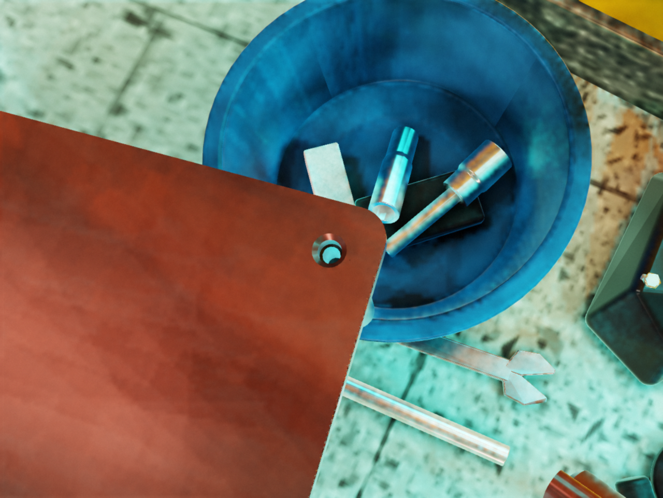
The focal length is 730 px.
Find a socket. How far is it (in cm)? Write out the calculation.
Position in the image: (462, 190)
Edges: (390, 256), (502, 149)
Size in pixels = sqrt((502 - 390)**2 + (256 - 149)**2) = 155 px
True size ~ 10.4 cm
Distance = focal length * true size / size in pixels = 730 * 10.4 / 155 = 49.0 cm
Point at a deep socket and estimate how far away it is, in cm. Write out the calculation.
Position in the image: (396, 163)
Edges: (379, 170), (409, 178)
Size in pixels = sqrt((409 - 379)**2 + (178 - 170)**2) = 31 px
True size ~ 2.1 cm
Distance = focal length * true size / size in pixels = 730 * 2.1 / 31 = 49.5 cm
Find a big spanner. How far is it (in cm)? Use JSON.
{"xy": [467, 357], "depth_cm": 50.6}
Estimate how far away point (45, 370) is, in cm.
26.5
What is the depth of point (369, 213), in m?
0.27
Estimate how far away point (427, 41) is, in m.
0.52
